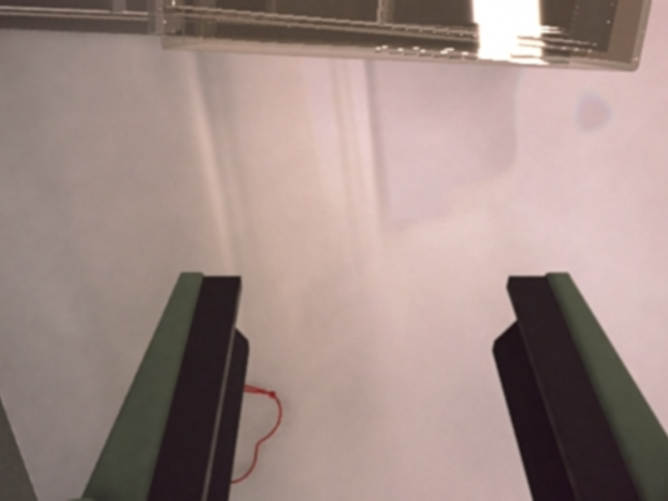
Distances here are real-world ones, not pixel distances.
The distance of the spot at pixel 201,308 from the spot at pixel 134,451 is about 31 mm.
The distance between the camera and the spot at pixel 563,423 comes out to 96 mm.
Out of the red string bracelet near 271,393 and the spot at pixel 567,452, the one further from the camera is the red string bracelet near 271,393.
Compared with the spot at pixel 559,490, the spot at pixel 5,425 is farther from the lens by 987 mm.
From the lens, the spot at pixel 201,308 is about 116 mm away.
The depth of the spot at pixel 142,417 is 96 mm.
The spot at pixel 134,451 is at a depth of 91 mm.
